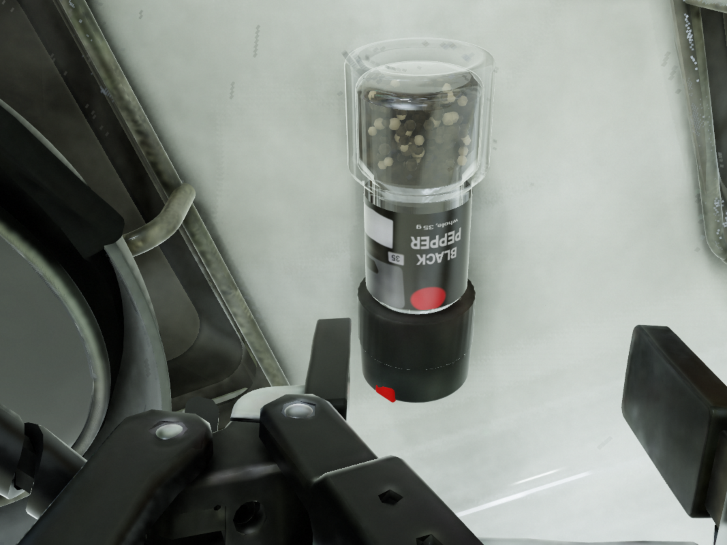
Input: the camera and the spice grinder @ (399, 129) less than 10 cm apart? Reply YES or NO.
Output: NO
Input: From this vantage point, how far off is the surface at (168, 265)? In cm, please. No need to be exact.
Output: 30 cm
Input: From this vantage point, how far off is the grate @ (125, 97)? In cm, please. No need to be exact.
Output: 24 cm
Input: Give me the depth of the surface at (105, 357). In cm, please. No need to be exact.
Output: 21 cm
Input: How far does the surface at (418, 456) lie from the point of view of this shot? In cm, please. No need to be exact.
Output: 33 cm
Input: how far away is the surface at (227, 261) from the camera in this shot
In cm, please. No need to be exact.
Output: 28 cm
